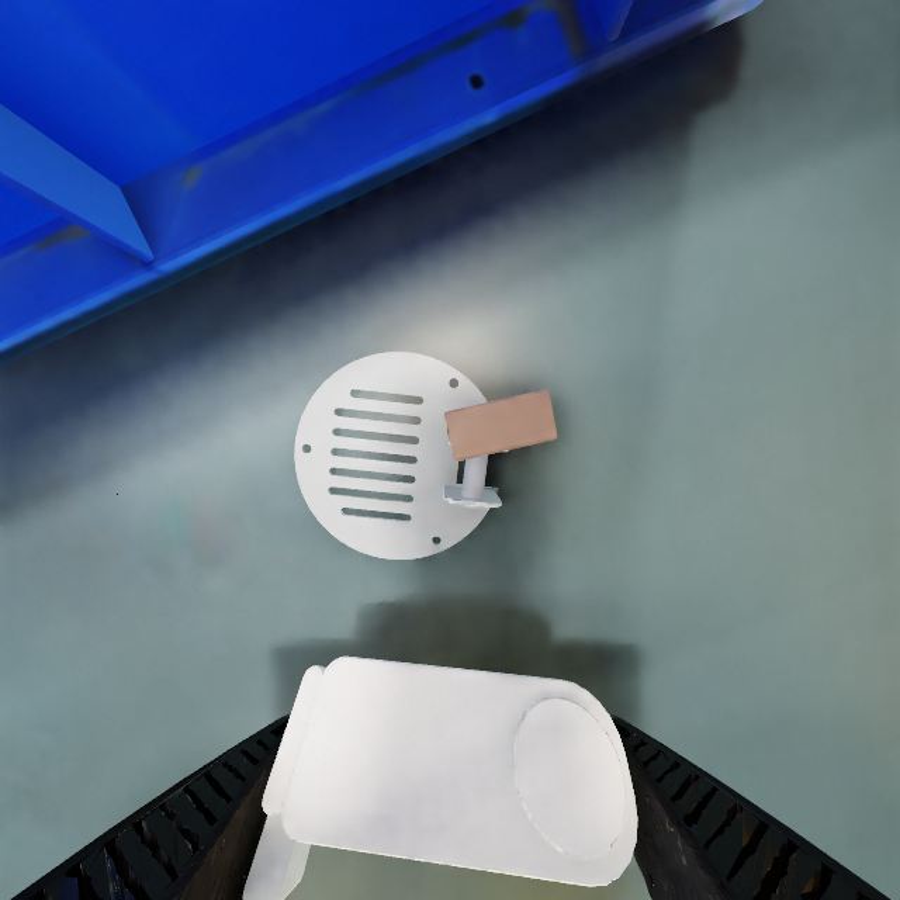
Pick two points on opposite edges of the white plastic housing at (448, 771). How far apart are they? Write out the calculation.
Physical span ≈ 7.1 cm
Edges: (268, 780), (626, 764)
Apparent span = √((626 − 268)² + (780 − 764)²) = 358 px
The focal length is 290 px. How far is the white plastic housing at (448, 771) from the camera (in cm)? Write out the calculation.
Distance from the camera = focal length × physical span ÷ apparent span = 290 × 7.1 ÷ 358 = 5.8 cm
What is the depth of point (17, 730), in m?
0.112
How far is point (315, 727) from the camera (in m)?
0.062
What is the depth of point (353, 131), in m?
0.080
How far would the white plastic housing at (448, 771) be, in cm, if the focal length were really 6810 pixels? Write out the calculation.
Distance from the camera = focal length × physical span ÷ apparent span = 6810 × 7.1 ÷ 358 = 135.1 cm
